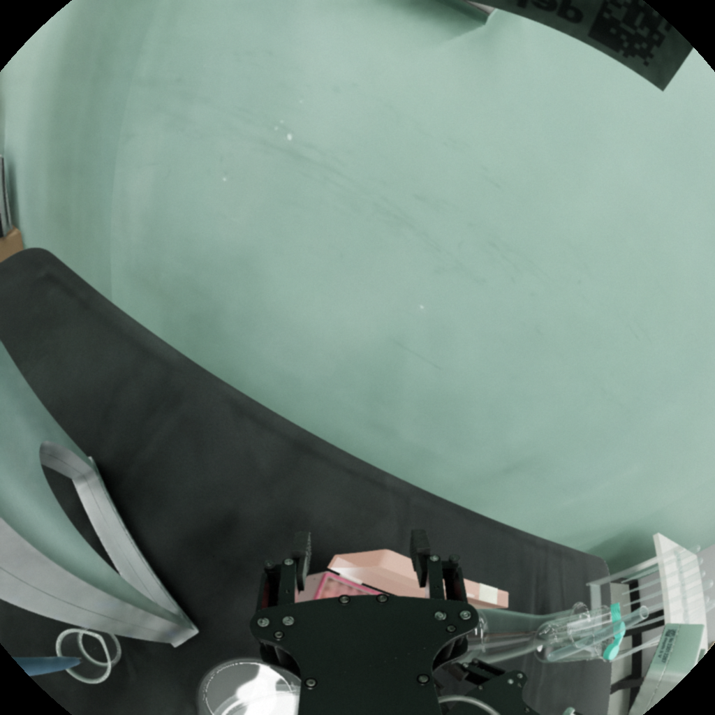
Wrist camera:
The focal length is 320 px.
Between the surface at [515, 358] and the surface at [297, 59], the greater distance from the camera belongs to the surface at [515, 358].
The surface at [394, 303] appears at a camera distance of 20.2 in.
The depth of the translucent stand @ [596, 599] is 12.7 in.
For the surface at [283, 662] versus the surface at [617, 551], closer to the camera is the surface at [283, 662].
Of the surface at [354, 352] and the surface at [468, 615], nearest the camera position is the surface at [468, 615].
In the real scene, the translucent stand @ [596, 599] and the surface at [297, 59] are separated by 38.6 in, point to point.
